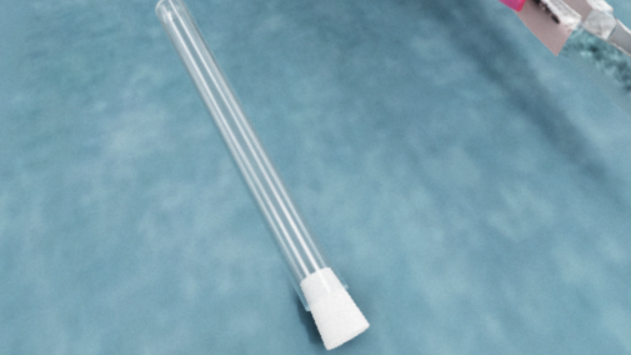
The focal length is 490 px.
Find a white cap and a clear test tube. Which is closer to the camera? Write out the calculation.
White cap: at (334, 330), depth ≈ 19.1 cm
Clear test tube: at (286, 216), depth ≈ 21.6 cm
Comparison: 19.1 < 21.6
Closer to the camera: white cap
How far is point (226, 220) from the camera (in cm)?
23.7
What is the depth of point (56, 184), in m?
0.251
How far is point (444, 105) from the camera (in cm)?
27.0
